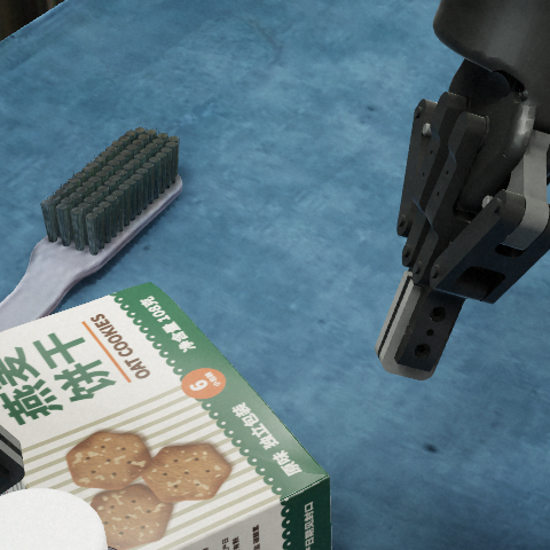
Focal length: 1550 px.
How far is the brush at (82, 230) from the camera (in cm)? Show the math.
Real size ≈ 4.3 cm
Edges: (50, 195), (109, 259)
Apparent size = √((109 - 50)² + (259 - 195)²) = 87 px
Depth = focal length × real size / apparent size = 1550 × 4.3 / 87 = 76.6 cm
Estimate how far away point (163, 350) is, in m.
0.650
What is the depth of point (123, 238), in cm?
77.4
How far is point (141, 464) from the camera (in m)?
0.598
